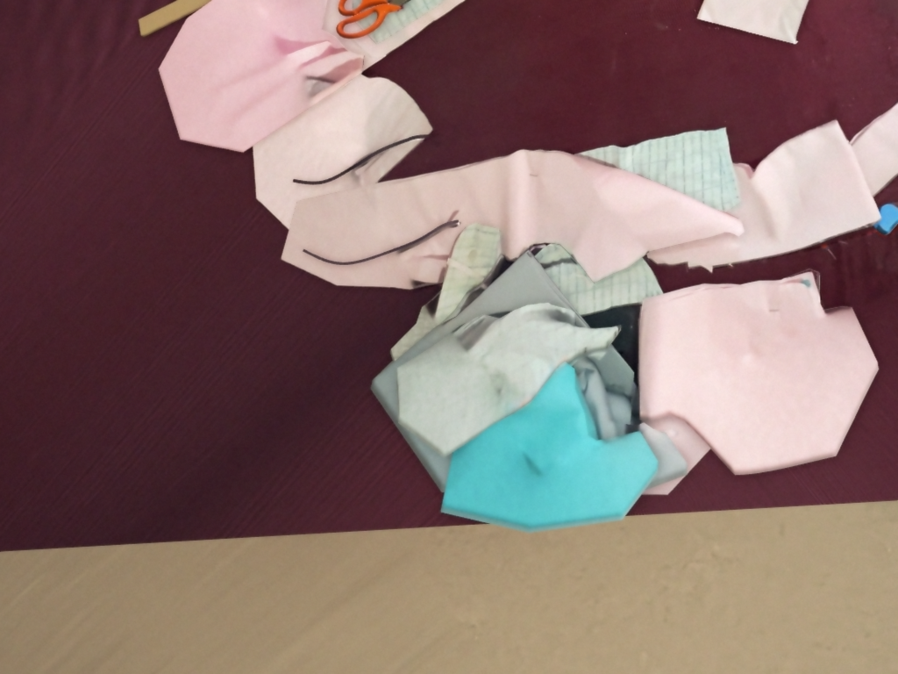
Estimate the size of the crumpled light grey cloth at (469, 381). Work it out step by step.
Real size ≈ 25.8 cm
Edge pixels: (403, 426), (573, 311)
Size in the image = √((573 − 403)² + (426 − 311)²) = 205 px
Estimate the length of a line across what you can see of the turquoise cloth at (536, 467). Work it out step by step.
Real size ≈ 15.8 cm
Edge pixels: (499, 421), (583, 524)
Size in the image = √((583 − 499)² + (524 − 421)²) = 133 px
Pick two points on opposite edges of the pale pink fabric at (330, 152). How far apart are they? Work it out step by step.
Real size ≈ 26.8 cm
Edge pixels: (259, 200), (413, 99)
Size in the image = √((413 − 259)² + (200 − 99)²) = 184 px
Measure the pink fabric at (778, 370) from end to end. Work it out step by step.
Real size ≈ 25.9 cm
Edge pixels: (638, 391), (875, 357)
Size in the image = √((875 − 638)² + (391 − 357)²) = 239 px
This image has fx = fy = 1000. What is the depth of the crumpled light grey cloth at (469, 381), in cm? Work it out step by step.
Distance = focal length × real size / size in the image = 1000 × 25.8 / 205 = 125.9 cm
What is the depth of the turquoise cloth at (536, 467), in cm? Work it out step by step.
Distance = focal length × real size / size in the image = 1000 × 15.8 / 133 = 118.8 cm
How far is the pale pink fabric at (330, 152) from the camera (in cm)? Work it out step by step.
Distance = focal length × real size / size in the image = 1000 × 26.8 / 184 = 145.7 cm
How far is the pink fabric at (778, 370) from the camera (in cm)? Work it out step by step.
Distance = focal length × real size / size in the image = 1000 × 25.9 / 239 = 108.4 cm
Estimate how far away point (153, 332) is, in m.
1.481
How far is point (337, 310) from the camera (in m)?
1.369
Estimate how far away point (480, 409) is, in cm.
121.6
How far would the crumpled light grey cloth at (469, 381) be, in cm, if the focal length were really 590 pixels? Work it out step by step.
Distance = focal length × real size / size in the image = 590 × 25.8 / 205 = 74.3 cm
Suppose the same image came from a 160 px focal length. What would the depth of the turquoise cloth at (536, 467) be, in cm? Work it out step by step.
Distance = focal length × real size / size in the image = 160 × 15.8 / 133 = 19.0 cm
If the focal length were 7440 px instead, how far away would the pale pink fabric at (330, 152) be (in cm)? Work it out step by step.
Distance = focal length × real size / size in the image = 7440 × 26.8 / 184 = 1083.7 cm
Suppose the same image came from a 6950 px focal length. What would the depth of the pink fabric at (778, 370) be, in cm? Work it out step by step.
Distance = focal length × real size / size in the image = 6950 × 25.9 / 239 = 753.2 cm
